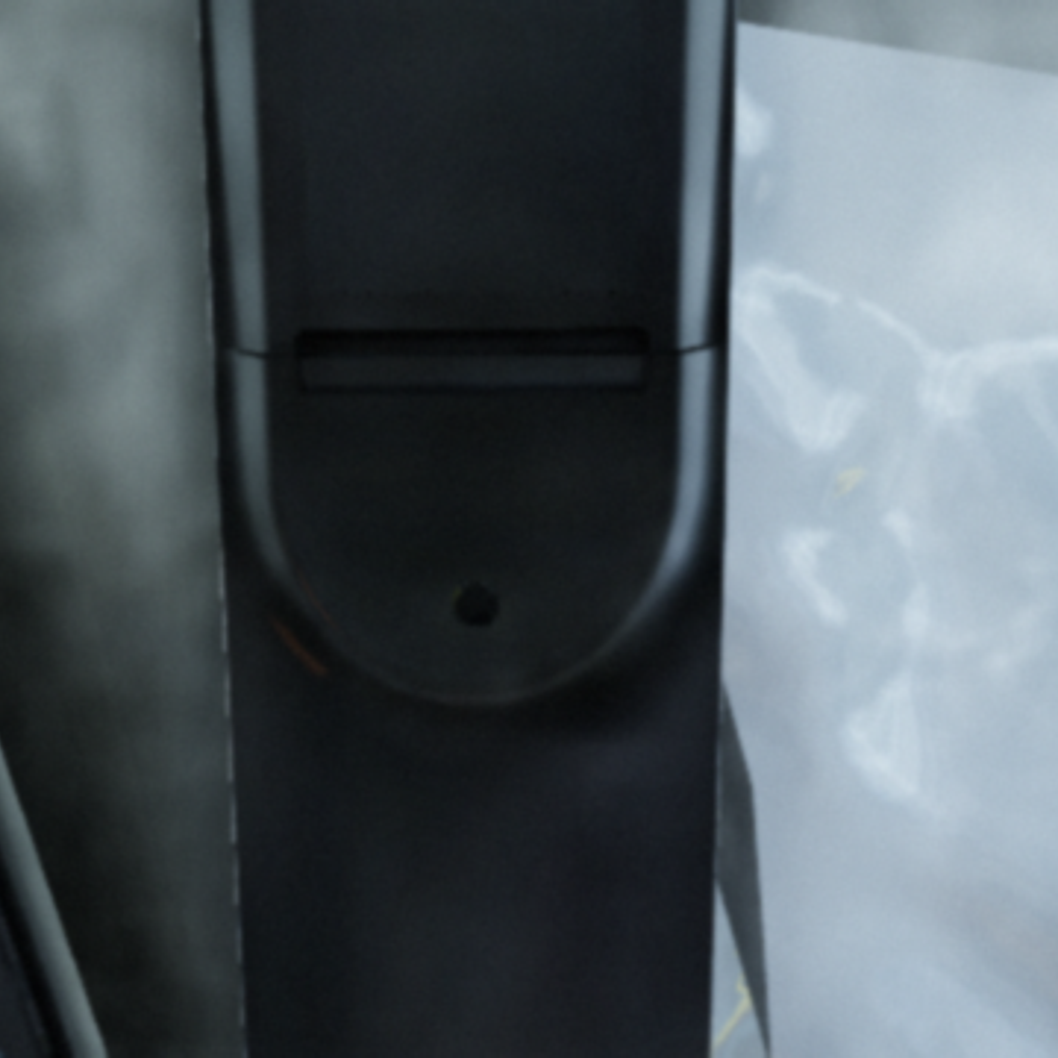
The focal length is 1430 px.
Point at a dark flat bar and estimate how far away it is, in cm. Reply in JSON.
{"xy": [377, 662], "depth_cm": 13.1}
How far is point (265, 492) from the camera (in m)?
0.13
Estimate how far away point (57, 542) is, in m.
0.16
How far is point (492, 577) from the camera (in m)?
0.13
